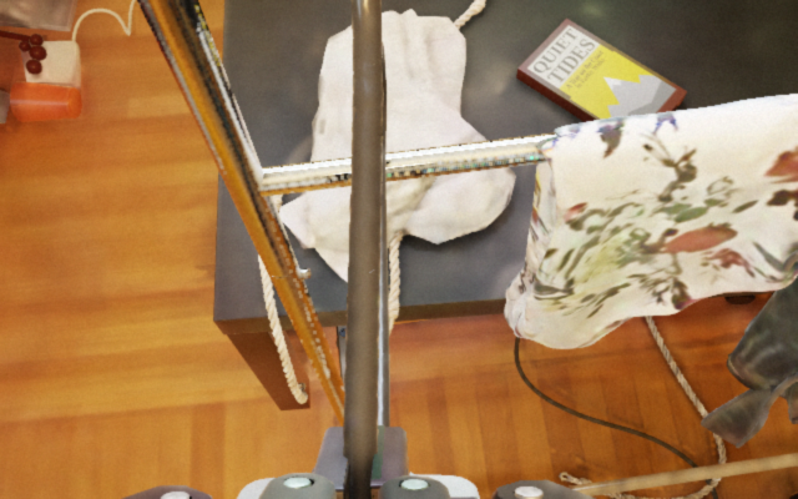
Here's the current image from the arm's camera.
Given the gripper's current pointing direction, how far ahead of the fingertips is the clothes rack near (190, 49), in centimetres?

17 centimetres.

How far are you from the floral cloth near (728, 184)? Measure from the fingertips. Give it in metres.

0.41 metres.

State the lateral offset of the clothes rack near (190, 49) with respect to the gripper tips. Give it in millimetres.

Left 85 millimetres.

